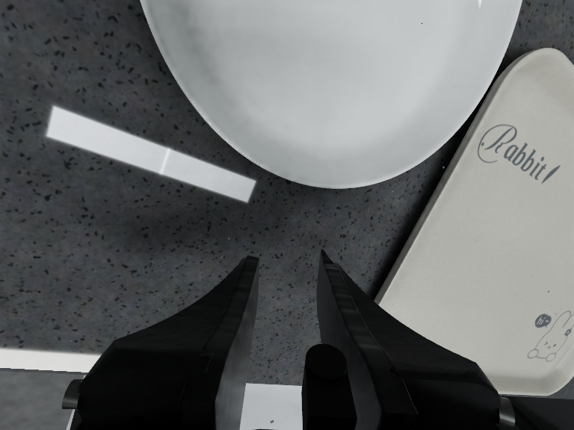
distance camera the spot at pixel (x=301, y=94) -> ~14.6 centimetres
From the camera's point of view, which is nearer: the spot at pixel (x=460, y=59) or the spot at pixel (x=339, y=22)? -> the spot at pixel (x=339, y=22)
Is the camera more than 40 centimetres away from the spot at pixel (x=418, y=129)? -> no
